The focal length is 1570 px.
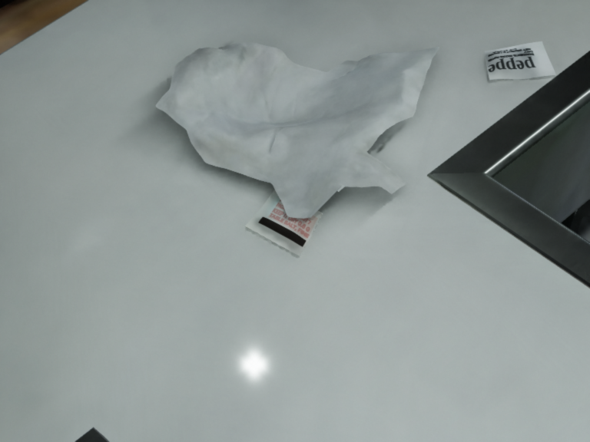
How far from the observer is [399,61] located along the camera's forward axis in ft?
2.301

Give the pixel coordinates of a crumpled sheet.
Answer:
(335, 132)

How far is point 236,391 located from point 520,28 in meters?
0.239

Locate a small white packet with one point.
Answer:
(531, 61)

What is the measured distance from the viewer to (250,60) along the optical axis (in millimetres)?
712

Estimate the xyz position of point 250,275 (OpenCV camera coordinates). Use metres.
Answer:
(-0.018, 0.022, 0.640)

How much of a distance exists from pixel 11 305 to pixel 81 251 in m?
0.038

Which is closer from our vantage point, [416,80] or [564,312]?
[564,312]

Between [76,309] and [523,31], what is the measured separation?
25.0 cm

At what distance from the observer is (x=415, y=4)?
74.7 centimetres

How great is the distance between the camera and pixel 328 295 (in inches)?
24.81

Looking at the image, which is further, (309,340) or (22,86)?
(22,86)

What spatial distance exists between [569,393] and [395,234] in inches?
4.10

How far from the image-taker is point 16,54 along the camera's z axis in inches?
29.18

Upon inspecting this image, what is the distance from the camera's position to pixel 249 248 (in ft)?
2.132

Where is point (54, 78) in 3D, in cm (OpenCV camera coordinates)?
(-11.2, -6.6, 72.8)

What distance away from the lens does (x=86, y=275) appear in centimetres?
64.5

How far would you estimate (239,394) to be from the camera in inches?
23.63

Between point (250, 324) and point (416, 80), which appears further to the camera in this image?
point (416, 80)
